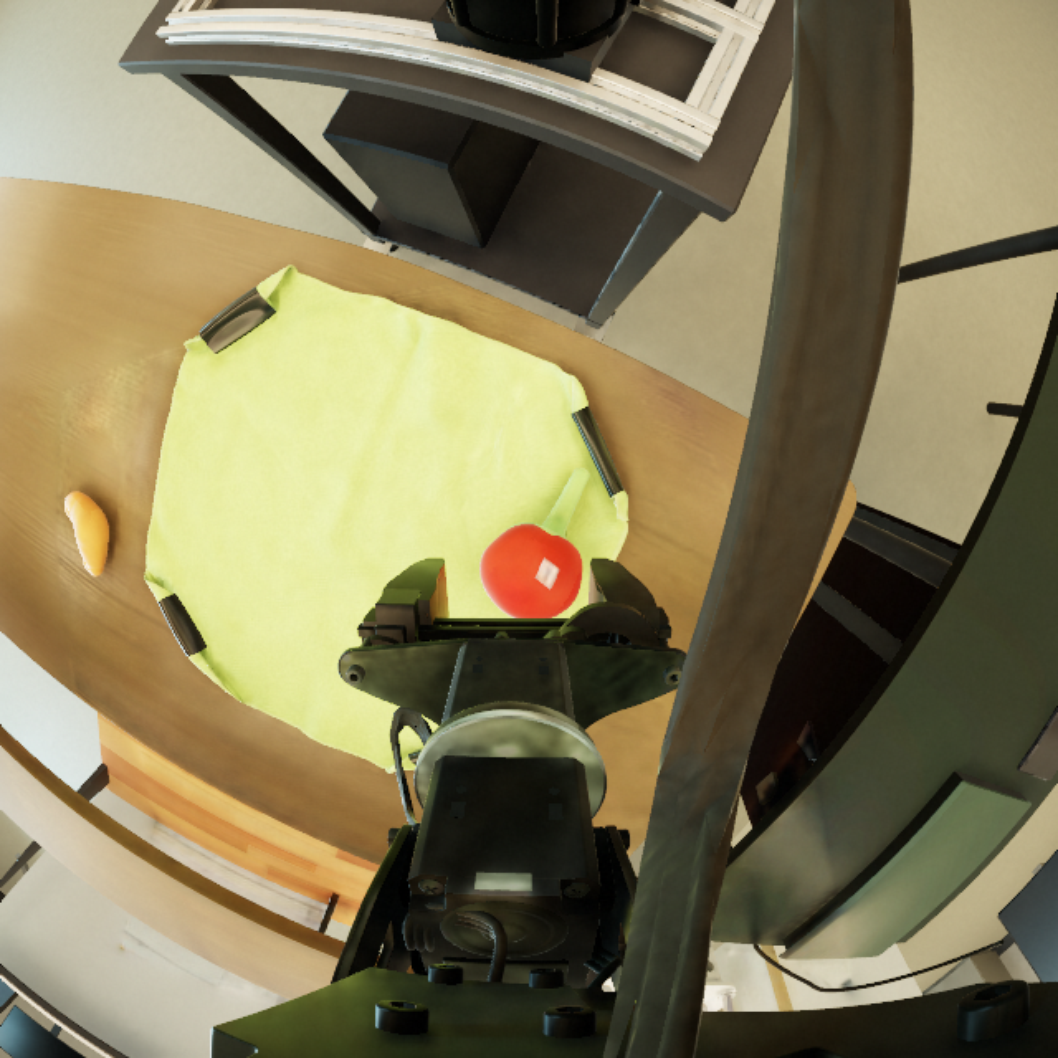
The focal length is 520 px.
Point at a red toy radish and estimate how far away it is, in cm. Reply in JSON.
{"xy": [531, 577], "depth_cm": 24.4}
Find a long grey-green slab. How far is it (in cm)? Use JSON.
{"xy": [900, 880], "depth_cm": 46.0}
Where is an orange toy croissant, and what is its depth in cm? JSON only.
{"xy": [88, 523], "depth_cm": 27.8}
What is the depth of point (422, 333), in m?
0.26
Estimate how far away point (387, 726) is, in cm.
33.0
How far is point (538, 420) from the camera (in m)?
0.28
